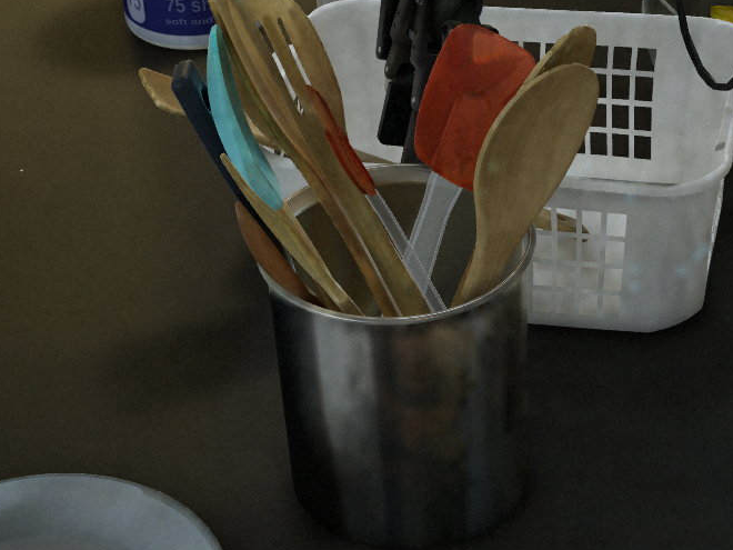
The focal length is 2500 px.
Operator: distance from camera to the wooden utensil located at (544, 131) (meters)? Number only.
Robot: 1.22
Operator: depth of the small red scraper located at (348, 161)
Use meters. Number only.
Robot: 1.28
Operator: In this picture, how far from the camera is the wooden spatula located at (268, 100) (meters)? Number only.
Robot: 1.29
Operator: Please identify which of point (109, 165) and point (519, 312) is nearest the camera.
Robot: point (519, 312)
